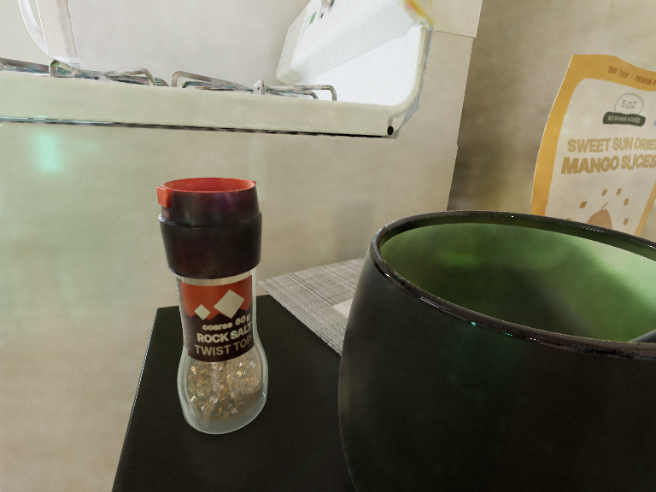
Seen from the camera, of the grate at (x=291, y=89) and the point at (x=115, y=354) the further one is the grate at (x=291, y=89).
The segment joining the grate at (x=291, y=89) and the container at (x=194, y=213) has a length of 419mm.
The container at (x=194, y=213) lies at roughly 120mm from the camera.
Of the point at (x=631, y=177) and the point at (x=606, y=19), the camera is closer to the point at (x=631, y=177).
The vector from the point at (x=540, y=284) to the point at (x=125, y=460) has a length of 195mm.
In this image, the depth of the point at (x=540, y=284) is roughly 134mm.
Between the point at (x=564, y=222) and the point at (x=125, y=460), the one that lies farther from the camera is the point at (x=125, y=460).
